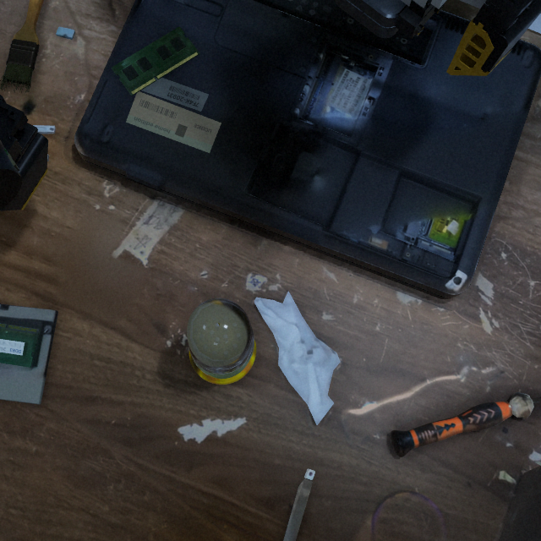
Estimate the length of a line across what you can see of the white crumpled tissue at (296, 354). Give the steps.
True size ~ 3.9 cm
Edges: (279, 366), (319, 340)
Apparent size = sqrt((319 - 279)**2 + (366 - 340)**2) = 48 px
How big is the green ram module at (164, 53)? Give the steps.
True size ~ 6.8 cm
Edges: (121, 81), (189, 39)
Apparent size = sqrt((189 - 121)**2 + (81 - 39)**2) = 80 px
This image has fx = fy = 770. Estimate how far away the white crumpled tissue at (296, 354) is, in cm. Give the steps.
Distance = focal length * true size / apparent size = 770 * 3.9 / 48 = 62.6 cm
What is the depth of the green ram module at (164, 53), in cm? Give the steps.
Distance = focal length * true size / apparent size = 770 * 6.8 / 80 = 65.5 cm
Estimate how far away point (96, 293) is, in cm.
61.7
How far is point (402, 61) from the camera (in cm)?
64.6
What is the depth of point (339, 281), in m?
0.631
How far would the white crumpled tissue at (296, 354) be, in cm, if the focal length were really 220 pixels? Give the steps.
Distance = focal length * true size / apparent size = 220 * 3.9 / 48 = 17.9 cm
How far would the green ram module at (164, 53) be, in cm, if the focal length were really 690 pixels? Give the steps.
Distance = focal length * true size / apparent size = 690 * 6.8 / 80 = 58.6 cm
